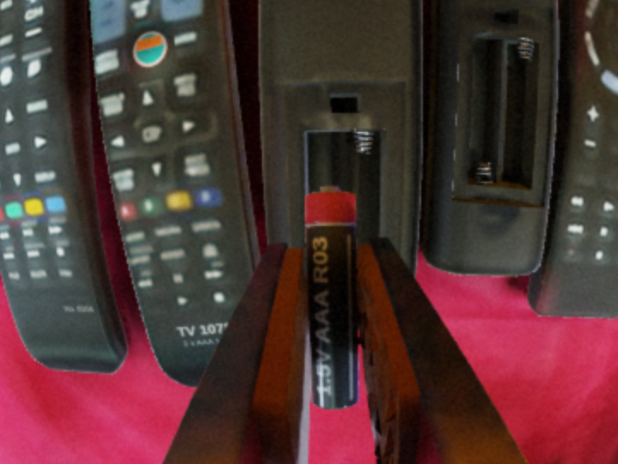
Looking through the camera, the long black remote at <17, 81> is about 0.109 meters away.
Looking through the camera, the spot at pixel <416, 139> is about 0.113 meters away.
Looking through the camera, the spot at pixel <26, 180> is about 0.118 meters away.
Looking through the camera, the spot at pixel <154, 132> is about 0.114 meters away.
